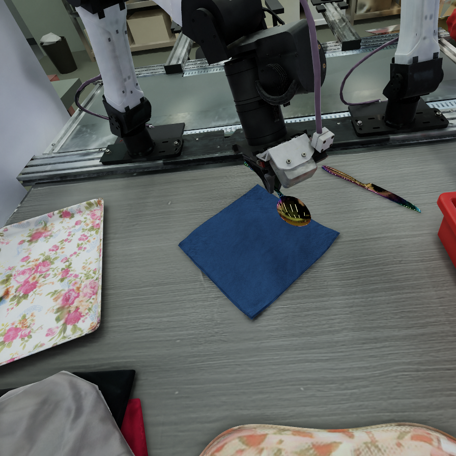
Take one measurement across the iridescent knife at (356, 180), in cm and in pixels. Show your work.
Physical size ≈ 19.7 cm
Endpoints: (322, 165), (419, 208)
Apparent size = sqrt((419 - 322)^2 + (208 - 165)^2) = 106 px
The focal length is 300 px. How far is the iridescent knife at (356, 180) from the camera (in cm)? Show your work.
Depth = focal length * physical size / apparent size = 300 * 19.7 / 106 = 55.8 cm
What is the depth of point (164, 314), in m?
0.453
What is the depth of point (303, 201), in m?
0.576
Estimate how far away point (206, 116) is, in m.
0.840
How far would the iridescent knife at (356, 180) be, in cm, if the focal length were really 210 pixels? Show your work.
Depth = focal length * physical size / apparent size = 210 * 19.7 / 106 = 39.0 cm
